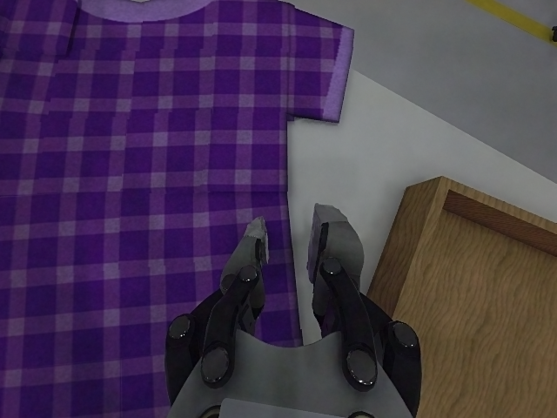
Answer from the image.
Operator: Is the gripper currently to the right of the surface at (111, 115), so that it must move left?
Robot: yes
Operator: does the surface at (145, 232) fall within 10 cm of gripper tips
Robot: no
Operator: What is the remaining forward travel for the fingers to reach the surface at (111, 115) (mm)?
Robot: approximately 94 mm
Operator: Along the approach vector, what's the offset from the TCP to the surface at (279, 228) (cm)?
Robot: approximately 2.1 cm
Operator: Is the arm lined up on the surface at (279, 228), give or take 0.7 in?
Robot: no
